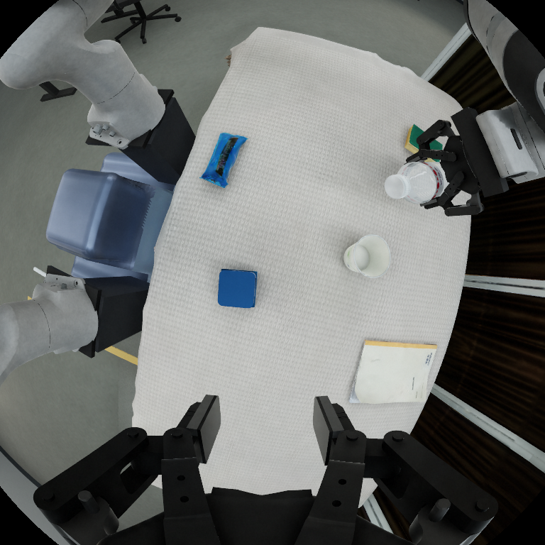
Operator: How far off is the white notebook at 372,381 from whoever took this picture (inches)? Digits only.
Robot: 17.3
Operator: distance camera the white paper cup at 365,255
Measure in inches. Digits only.
Robot: 17.4
Operator: Does the gap between the lens and the blue block at 242,293 exceed 7.6 in? Answer yes or no.
Robot: Yes.
Operator: How far is the blue packet at 221,160 from me, looking through this camera (inches)? Digits only.
Robot: 16.1
Operator: camera to pixel 396,485 distance pls
Measure in inches. Digits only.
Robot: 2.3
Operator: the depth at pixel 443,397 (inches)? Digits only.
Robot: 26.9
